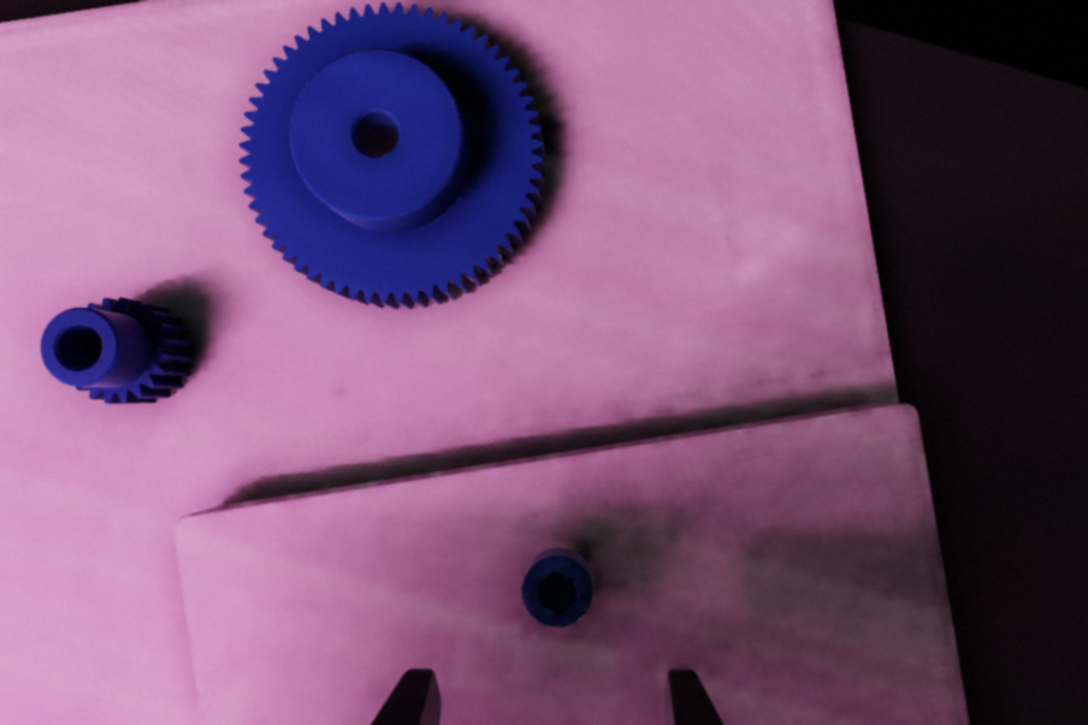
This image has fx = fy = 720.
(1) How wide must the gripper open to fit around the large blue disc at (438, 183)?
[A] 12.7 centimeters
[B] 4.2 centimeters
[C] 8.8 centimeters
[D] 6.1 centimeters
Solution: D
(2) Where along the depth axis is the large blue disc at (438, 183), counting from the camera?
[A] 13.6 centimeters
[B] 6.3 centimeters
[C] 2.9 centimeters
[D] 29.3 centimeters
Solution: A
